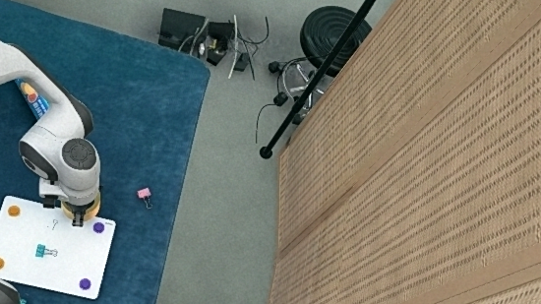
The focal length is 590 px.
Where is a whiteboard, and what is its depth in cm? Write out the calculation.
Position in the image: (11, 247)
Opposite edges: (37, 289), (58, 206)
Size in pixels = sqrt((58 - 37)**2 + (289 - 206)**2) = 86 px
Real size ~ 22.9 cm
Depth = focal length * real size / size in pixels = 590 * 22.9 / 86 = 157.1 cm
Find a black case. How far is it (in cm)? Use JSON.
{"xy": [171, 27], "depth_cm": 272.3}
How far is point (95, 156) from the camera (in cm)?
120.9
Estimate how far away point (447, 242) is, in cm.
117.8
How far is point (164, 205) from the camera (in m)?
1.64
